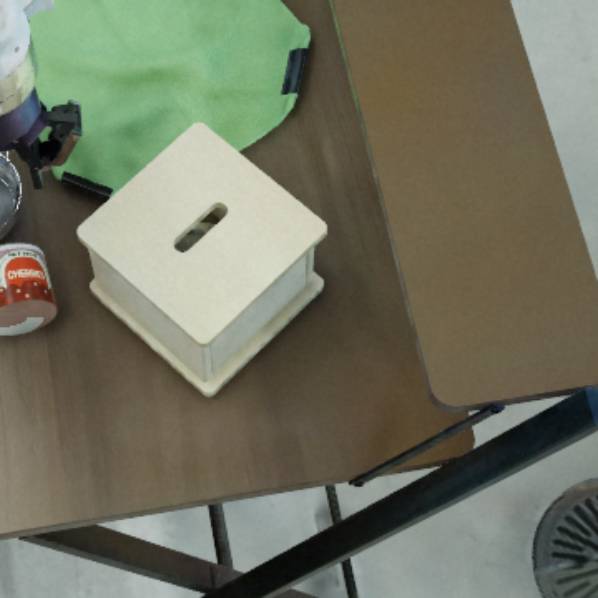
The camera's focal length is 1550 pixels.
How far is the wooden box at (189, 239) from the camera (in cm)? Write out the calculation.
Real size ~ 18.5 cm
Edge pixels: (131, 181), (280, 330)
Size in pixels = sqrt((280 - 131)**2 + (330 - 181)**2) = 211 px
Distance = focal length * real size / size in pixels = 1550 * 18.5 / 211 = 135.9 cm
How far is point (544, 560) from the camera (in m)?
1.94
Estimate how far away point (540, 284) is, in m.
1.20
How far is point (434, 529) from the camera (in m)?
1.97
